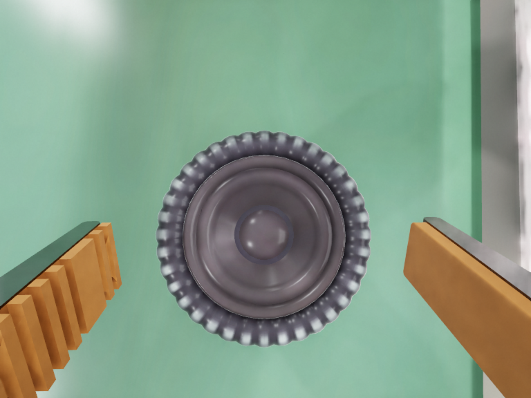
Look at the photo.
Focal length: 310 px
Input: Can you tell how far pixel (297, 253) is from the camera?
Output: Somewhere near 3.5 inches.
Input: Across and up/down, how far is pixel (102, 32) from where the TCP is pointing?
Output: 3.6 inches to the left and 2.7 inches up should do it.
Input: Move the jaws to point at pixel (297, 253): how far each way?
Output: 0.4 inches to the right and 0.3 inches down should do it.
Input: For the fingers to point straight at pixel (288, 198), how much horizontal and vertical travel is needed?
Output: The offset is 0.3 inches to the right and 0.3 inches up.
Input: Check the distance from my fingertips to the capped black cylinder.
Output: About 0.6 inches.
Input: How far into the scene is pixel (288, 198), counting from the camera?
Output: 3.5 inches, roughly.
